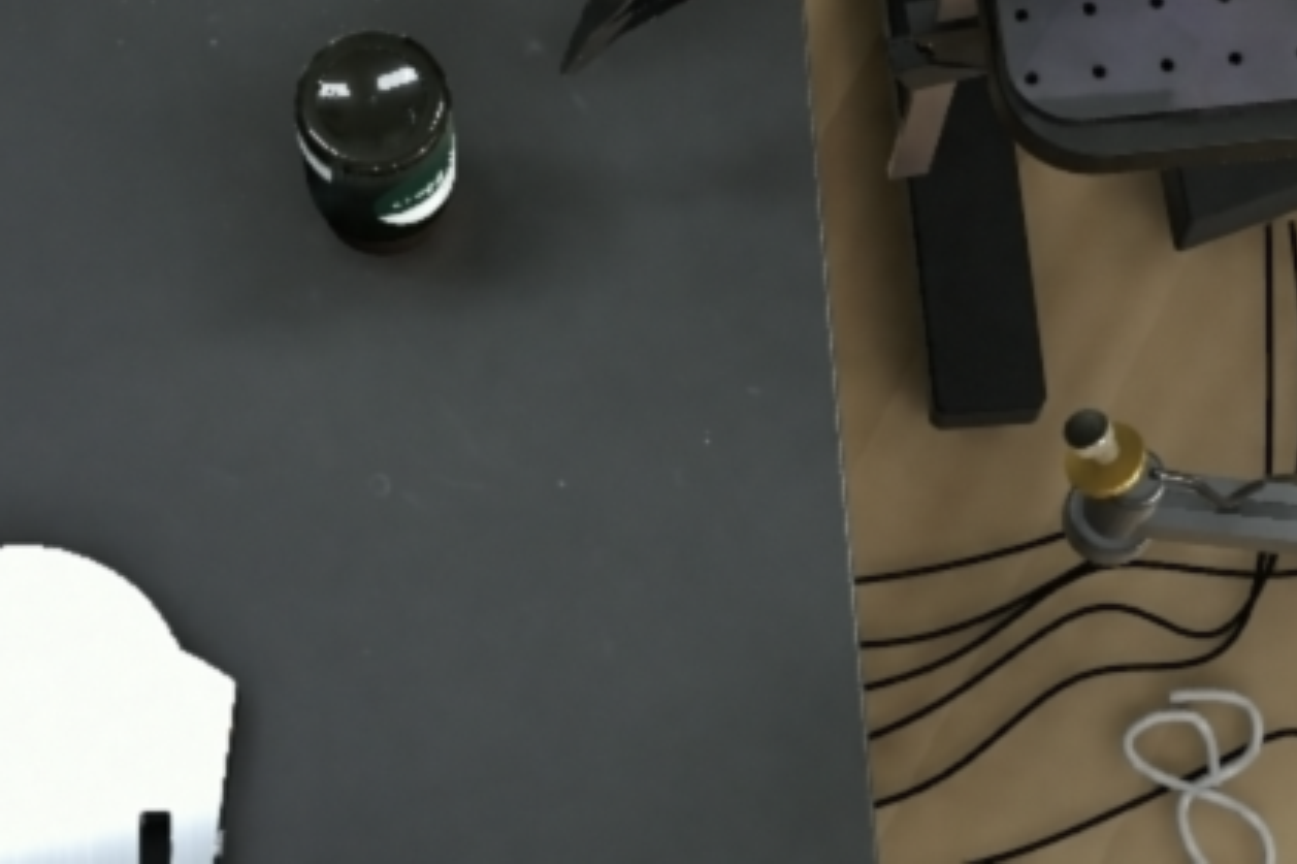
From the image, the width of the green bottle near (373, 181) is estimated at six centimetres.
